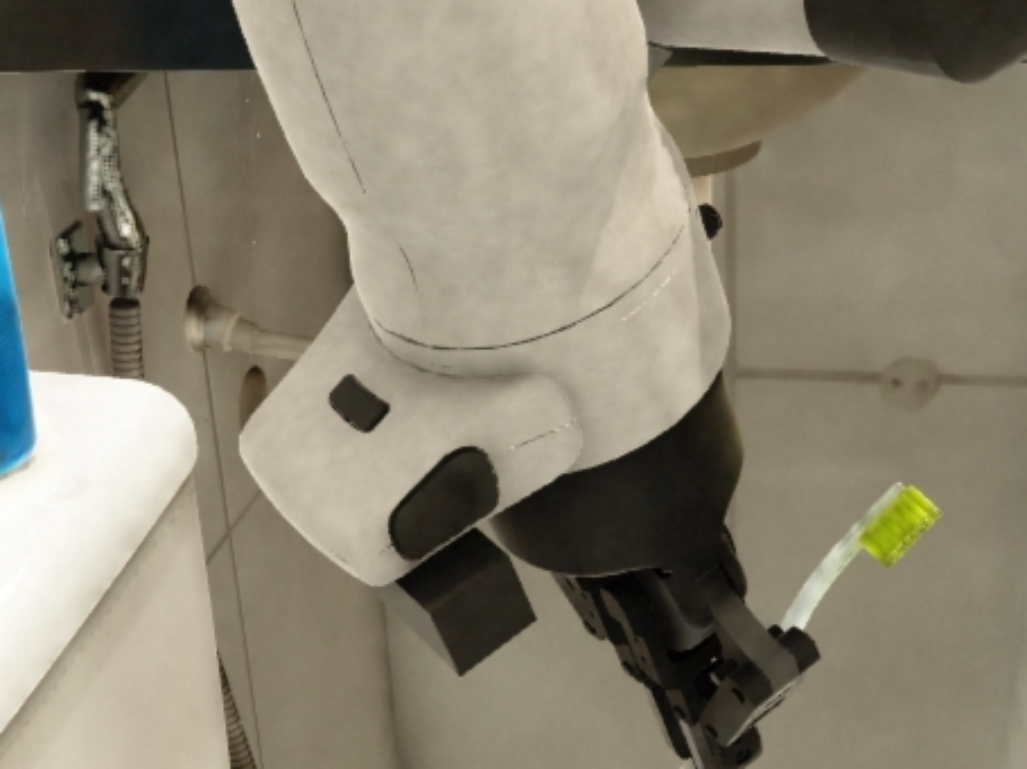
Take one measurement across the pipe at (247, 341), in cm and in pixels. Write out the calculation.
True size ≈ 5.8 cm
Edges: (185, 311), (283, 358)
Size in pixels = √((283 - 185)² + (358 - 311)²) = 109 px
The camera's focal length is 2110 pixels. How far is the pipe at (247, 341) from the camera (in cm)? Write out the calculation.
Depth = focal length · true size / size in pixels = 2110 · 5.8 / 109 = 112.3 cm
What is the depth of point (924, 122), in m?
1.230
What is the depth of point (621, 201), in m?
0.496
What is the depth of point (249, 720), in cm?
125.9
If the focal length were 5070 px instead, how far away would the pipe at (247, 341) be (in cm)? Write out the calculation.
Depth = focal length · true size / size in pixels = 5070 · 5.8 / 109 = 269.8 cm
